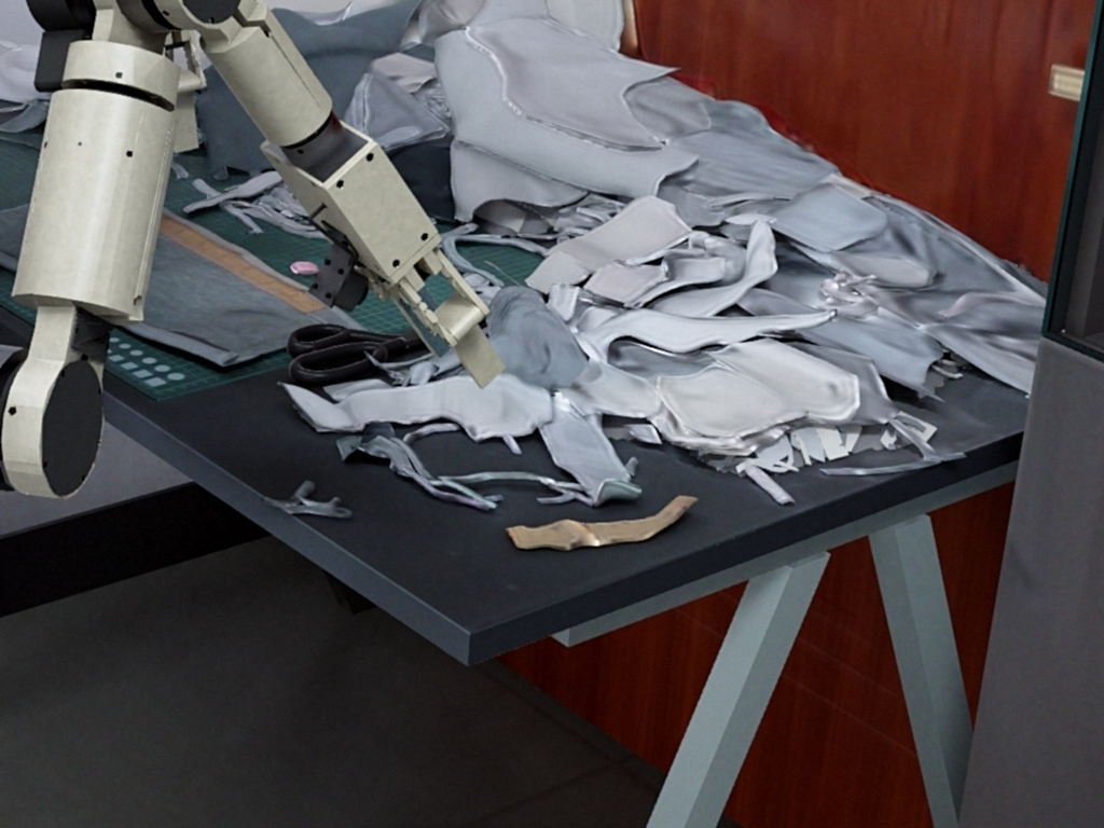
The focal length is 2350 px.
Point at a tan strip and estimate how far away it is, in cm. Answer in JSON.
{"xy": [639, 528], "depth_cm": 161.2}
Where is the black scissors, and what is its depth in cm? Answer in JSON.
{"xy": [322, 349], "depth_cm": 183.1}
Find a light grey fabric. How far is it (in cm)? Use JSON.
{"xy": [553, 141], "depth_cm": 216.7}
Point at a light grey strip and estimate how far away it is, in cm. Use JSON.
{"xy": [265, 178], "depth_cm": 217.8}
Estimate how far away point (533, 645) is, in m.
2.86
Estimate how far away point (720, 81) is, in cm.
239.1
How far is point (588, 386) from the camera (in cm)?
175.6
